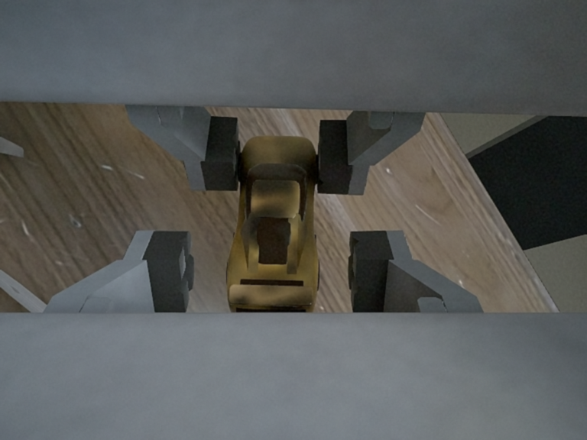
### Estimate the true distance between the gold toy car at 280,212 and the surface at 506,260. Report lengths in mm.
286

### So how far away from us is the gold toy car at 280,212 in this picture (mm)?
153

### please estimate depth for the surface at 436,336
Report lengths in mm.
102

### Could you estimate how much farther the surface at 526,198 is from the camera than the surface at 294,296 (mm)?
542

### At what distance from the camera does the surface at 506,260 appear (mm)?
392

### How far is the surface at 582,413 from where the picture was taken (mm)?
88

